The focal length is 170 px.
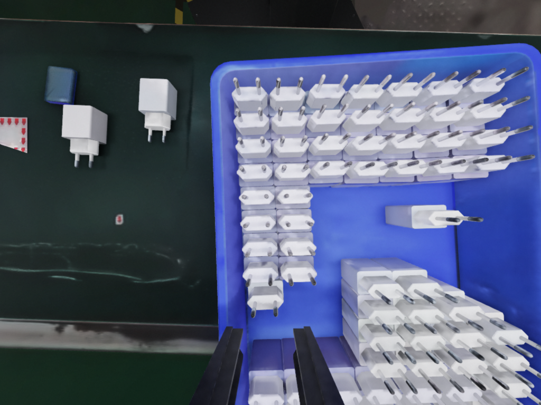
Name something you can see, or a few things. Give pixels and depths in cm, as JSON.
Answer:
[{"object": "white charger", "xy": [396, 145], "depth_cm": 16.3}, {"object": "blue block", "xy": [66, 82], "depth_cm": 23.7}]

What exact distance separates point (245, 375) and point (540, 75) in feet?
1.420

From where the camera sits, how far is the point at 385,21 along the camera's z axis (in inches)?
32.75

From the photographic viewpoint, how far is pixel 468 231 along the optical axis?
0.208 meters

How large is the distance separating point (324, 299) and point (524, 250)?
203 mm

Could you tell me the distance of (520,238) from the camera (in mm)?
167

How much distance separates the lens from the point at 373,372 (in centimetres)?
16.1

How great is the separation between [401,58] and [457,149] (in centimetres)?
11.2

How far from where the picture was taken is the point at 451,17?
82.2cm

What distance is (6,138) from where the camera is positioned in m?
0.243

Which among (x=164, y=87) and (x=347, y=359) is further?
(x=164, y=87)

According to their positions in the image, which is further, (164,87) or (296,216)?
(164,87)

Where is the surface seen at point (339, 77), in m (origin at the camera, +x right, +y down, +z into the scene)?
(0.072, -0.131, 0.176)

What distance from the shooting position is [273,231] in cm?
18.0

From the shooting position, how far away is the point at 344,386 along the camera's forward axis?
6.51 inches

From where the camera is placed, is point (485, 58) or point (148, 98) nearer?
point (485, 58)

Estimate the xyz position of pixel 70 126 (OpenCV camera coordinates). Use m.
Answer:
(-0.261, -0.099, 0.219)

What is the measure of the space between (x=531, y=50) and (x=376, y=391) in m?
0.347
